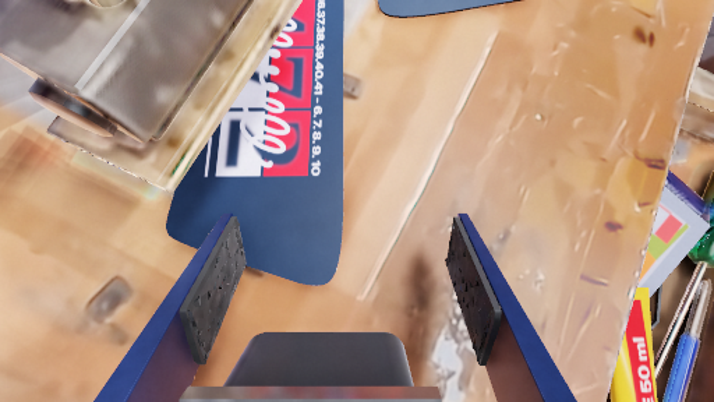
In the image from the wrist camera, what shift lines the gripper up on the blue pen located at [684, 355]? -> Right 9.5 inches, down 5.3 inches.
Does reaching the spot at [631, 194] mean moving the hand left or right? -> Right.
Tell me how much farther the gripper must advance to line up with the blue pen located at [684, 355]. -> 1.7 inches.
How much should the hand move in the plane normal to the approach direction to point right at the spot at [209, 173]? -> Left 2.8 inches, up 0.4 inches.
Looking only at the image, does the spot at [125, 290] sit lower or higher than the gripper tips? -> Lower.
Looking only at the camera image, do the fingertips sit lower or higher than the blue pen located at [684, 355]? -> Higher.
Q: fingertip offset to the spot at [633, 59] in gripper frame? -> Right 6.6 inches, up 2.2 inches, forward 3.9 inches.
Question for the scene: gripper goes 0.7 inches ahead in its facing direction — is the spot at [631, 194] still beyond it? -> Yes.
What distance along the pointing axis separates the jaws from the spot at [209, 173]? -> 1.8 inches.
